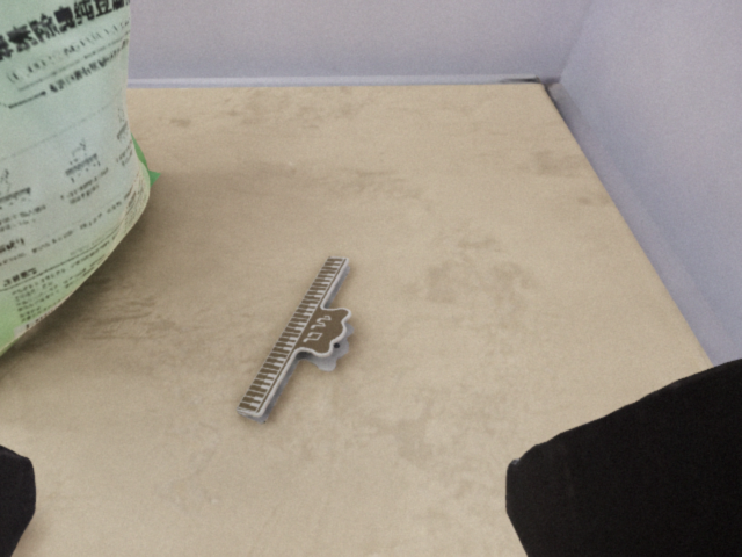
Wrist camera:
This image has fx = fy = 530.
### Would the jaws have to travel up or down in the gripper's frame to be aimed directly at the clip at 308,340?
down

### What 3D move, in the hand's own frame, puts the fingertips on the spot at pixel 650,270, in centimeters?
right 28.5 centimeters, down 4.4 centimeters and forward 32.1 centimeters

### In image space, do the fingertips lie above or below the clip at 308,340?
below

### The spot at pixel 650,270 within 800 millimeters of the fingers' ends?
yes

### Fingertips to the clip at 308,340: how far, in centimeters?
26.3 centimeters

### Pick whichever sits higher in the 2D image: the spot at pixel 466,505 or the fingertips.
the fingertips

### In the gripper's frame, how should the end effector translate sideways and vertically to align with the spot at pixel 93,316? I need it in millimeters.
left 146 millimeters and down 70 millimeters

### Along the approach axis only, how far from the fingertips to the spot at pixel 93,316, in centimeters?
28.7 centimeters

